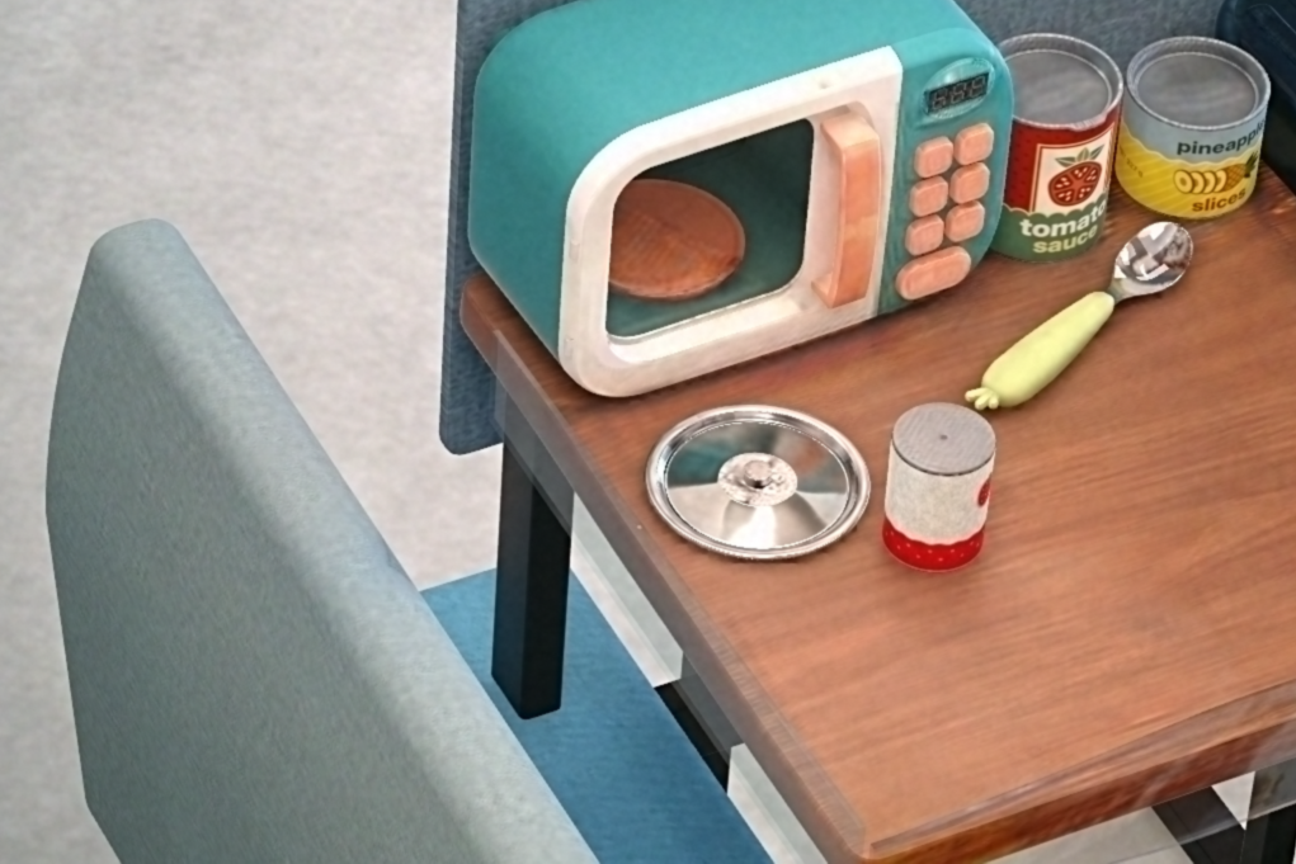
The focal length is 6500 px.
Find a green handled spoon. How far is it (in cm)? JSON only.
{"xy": [1164, 258], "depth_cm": 296.0}
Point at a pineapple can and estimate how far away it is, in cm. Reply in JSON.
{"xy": [1187, 111], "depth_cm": 297.3}
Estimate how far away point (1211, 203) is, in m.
2.987
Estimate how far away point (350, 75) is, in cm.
410.1
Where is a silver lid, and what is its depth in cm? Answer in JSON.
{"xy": [788, 454], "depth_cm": 285.2}
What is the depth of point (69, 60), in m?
4.092
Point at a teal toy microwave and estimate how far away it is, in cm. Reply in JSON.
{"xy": [670, 194], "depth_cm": 282.0}
